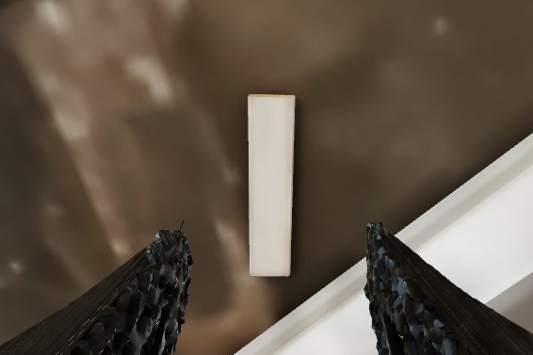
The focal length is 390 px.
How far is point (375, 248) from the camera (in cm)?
8.9
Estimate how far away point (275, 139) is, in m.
0.153
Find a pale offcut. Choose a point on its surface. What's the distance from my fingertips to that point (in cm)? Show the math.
Where the fingertips would meet: at (276, 247), depth ≈ 10.0 cm
Pale offcut: at (266, 212), depth ≈ 16.2 cm
Forward = object depth - fingertip depth = 16.2 - 10.0 = 6.2 cm
Right of the fingertips ≈ -0.7 cm
Down from the fingertips ≈ 0.2 cm
Distance = √(forward² + right² + down²) = √(6.2² + (-0.7)² + 0.2²) = 6.2 cm
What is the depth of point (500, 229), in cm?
15.2
